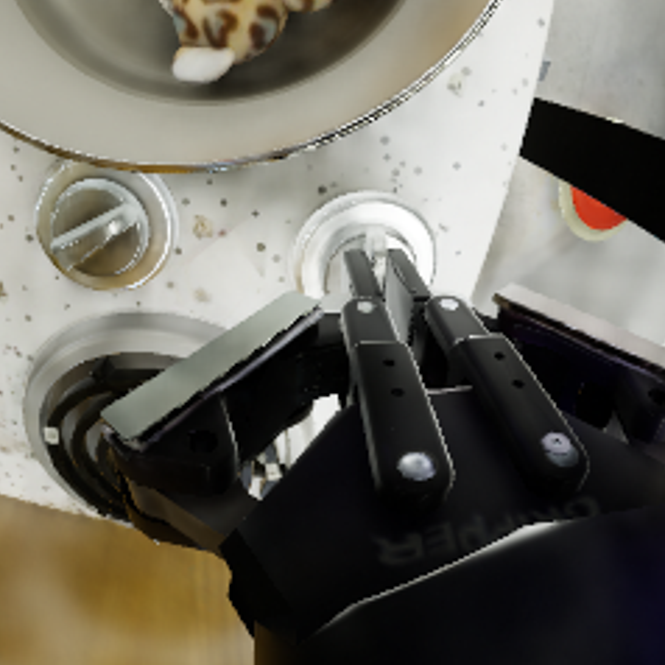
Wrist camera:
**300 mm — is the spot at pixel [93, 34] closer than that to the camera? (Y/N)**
Y

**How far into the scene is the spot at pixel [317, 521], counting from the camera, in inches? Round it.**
3 in

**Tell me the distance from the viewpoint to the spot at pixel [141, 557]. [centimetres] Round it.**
24 cm

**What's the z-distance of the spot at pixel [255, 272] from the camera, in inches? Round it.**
7 in

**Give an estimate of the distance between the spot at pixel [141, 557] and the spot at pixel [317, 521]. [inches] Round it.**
8 in

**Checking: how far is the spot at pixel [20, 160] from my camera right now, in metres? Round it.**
0.15 m

